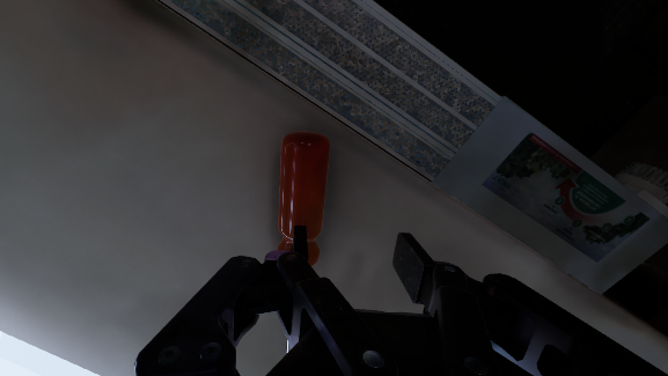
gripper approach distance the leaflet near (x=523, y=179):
193 mm
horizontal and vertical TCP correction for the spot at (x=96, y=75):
left by 156 mm / up by 93 mm
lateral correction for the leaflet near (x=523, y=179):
right by 240 mm
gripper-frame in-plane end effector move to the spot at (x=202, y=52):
left by 88 mm / up by 106 mm
